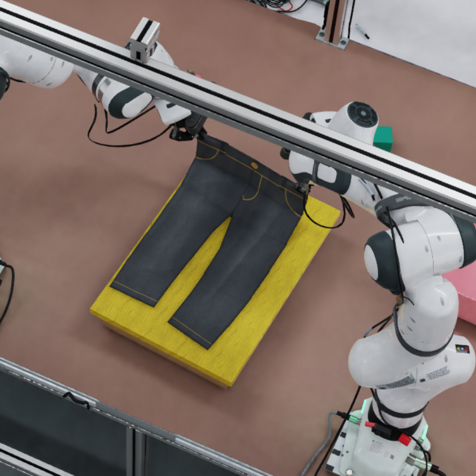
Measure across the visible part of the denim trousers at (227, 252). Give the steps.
True size ≈ 29.1 cm
Edges: (160, 213), (267, 275)
Size in pixels = √((267 − 160)² + (275 − 213)²) = 124 px
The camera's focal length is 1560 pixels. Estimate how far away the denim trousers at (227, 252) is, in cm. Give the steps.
Depth = focal length × true size / size in pixels = 1560 × 29.1 / 124 = 366.1 cm
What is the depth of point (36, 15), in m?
2.498
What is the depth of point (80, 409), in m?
4.253
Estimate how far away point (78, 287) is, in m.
3.583
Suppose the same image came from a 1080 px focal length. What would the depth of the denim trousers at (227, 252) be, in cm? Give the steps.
Depth = focal length × true size / size in pixels = 1080 × 29.1 / 124 = 253.5 cm
